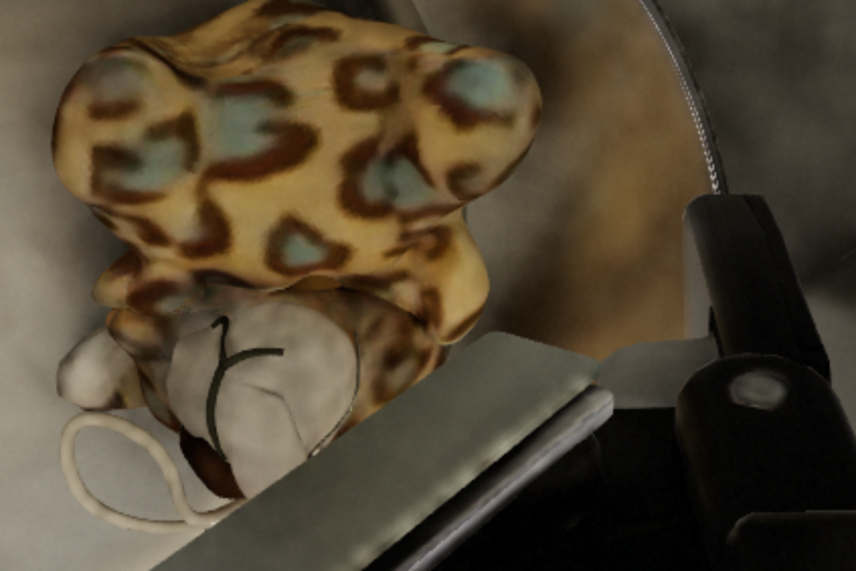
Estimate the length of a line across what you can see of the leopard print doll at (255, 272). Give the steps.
True size ~ 5.9 cm
Edge pixels: (186, 532), (326, 8)
Apparent size = sqrt((326 - 186)**2 + (532 - 8)**2) = 542 px
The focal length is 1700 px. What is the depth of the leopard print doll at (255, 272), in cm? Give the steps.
Distance from the camera = focal length * true size / apparent size = 1700 * 5.9 / 542 = 18.5 cm
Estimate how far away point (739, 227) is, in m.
0.157
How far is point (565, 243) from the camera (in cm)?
19.3
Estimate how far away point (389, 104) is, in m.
0.181
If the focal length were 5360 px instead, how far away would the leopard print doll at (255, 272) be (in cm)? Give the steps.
Distance from the camera = focal length * true size / apparent size = 5360 * 5.9 / 542 = 58.3 cm
